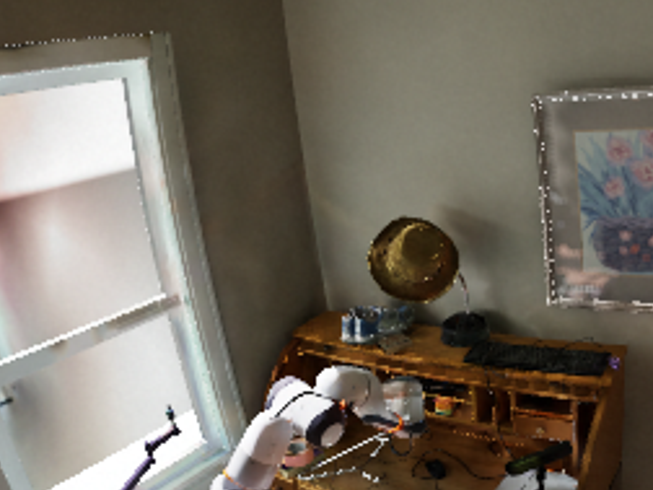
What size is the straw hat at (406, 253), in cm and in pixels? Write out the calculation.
True span: about 29.0 cm
Opposite edges: (383, 230), (445, 292)
Span in pixels = sqrt((445 - 383)^2 + (292 - 230)^2) = 88 px
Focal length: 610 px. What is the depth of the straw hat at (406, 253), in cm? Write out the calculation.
Depth = focal length * true span / span in pixels = 610 * 29.0 / 88 = 201.0 cm
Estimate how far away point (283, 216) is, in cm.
233.4
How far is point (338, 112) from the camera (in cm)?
229.9
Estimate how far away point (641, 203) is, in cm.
171.9
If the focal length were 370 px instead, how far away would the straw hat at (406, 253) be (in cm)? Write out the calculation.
Depth = focal length * true span / span in pixels = 370 * 29.0 / 88 = 121.9 cm
